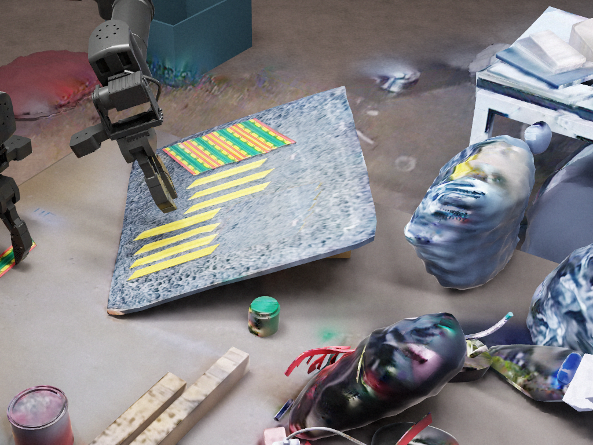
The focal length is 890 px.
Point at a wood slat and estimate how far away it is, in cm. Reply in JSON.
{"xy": [228, 368], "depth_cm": 150.5}
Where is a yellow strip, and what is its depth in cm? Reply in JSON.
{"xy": [189, 233], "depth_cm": 177.1}
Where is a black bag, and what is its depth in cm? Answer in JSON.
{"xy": [385, 377], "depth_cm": 134.4}
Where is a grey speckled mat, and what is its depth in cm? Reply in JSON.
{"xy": [322, 185], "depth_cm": 176.2}
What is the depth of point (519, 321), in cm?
167.9
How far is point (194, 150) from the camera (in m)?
2.02
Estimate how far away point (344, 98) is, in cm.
200.0
